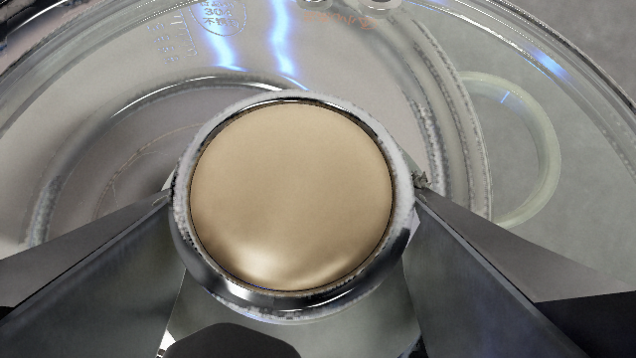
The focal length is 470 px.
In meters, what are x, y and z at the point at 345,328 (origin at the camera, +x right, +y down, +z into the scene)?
(0.006, 0.032, 0.100)

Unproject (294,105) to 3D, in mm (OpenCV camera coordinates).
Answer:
(-5, -14, 92)

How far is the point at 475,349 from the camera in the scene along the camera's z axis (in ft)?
0.212

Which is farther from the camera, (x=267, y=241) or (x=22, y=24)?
(x=22, y=24)

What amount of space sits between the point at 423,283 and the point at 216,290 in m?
0.037

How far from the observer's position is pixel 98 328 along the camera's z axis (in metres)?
0.066

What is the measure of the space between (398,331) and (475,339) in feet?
0.125

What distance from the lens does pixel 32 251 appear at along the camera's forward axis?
0.220 feet

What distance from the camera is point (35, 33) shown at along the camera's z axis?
0.209 m

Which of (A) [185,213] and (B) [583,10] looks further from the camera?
(B) [583,10]

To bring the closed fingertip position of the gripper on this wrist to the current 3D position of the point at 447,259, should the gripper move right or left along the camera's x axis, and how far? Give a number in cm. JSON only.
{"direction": "right", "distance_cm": 2.5}

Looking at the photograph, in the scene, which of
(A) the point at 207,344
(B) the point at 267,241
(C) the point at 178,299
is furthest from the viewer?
(C) the point at 178,299

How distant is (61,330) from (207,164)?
37mm

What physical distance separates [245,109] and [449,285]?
0.050 meters

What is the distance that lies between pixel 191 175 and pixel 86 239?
22 mm

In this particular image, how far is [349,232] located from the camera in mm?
80

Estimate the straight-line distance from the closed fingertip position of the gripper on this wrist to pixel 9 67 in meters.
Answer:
0.117

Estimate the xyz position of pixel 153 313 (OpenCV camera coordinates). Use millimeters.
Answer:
(-29, 24, 84)

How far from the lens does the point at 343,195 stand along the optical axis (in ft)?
0.271

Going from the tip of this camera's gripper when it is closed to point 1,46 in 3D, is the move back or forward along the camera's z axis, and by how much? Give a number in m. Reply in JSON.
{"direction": "forward", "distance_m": 0.093}

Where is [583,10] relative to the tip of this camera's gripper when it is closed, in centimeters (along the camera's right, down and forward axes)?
(20.9, -13.5, 25.3)

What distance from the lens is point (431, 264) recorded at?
81mm

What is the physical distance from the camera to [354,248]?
0.080m

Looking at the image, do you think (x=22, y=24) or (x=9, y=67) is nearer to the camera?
(x=9, y=67)

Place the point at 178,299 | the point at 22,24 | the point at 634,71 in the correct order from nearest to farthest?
the point at 178,299 → the point at 22,24 → the point at 634,71

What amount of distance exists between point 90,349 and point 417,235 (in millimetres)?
56

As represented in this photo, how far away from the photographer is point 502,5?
0.558 ft
